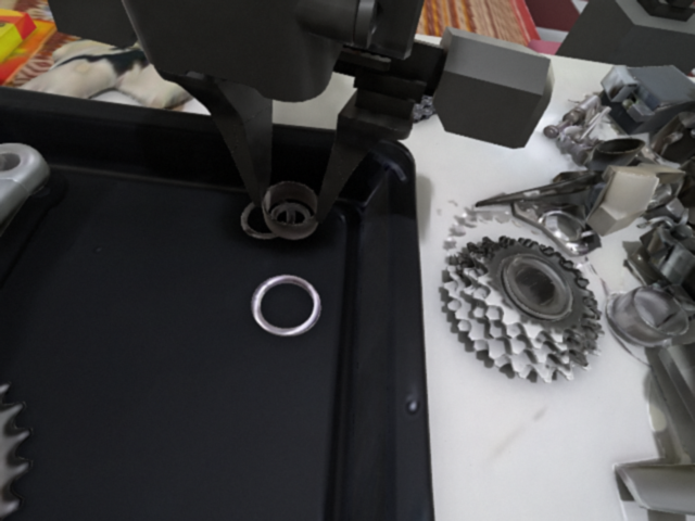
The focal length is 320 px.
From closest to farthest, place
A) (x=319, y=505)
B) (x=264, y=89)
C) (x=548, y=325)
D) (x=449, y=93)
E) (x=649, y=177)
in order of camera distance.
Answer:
1. (x=264, y=89)
2. (x=449, y=93)
3. (x=319, y=505)
4. (x=548, y=325)
5. (x=649, y=177)

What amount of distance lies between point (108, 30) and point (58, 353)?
0.478 feet

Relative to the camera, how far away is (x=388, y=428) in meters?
0.132

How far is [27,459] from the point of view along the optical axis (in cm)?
13.3

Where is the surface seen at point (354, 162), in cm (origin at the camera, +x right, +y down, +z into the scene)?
(0.3, -4.6, 14.8)

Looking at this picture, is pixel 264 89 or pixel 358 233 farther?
pixel 358 233

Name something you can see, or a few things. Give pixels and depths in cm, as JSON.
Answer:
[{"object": "metal ring", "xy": [299, 330], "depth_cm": 16.7}, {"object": "grey freewheel cassette", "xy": [516, 291], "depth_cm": 17.1}, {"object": "metal bearing cup", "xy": [310, 224], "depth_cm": 18.2}, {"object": "bracket", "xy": [623, 186], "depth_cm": 19.4}, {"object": "bicycle component", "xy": [672, 264], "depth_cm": 20.4}]

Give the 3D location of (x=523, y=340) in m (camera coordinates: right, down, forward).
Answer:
(0.093, 0.042, 0.168)

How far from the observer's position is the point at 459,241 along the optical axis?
0.222m

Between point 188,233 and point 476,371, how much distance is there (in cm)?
18.8

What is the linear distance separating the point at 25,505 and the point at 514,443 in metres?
0.217

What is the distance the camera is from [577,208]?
24.2 cm

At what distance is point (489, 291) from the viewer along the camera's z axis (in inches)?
6.91

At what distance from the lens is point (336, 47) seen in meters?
0.080

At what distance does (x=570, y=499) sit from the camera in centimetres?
15.2

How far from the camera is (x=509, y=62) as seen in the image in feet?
0.343

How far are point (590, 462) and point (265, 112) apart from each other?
9.69 inches

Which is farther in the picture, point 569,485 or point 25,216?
point 25,216
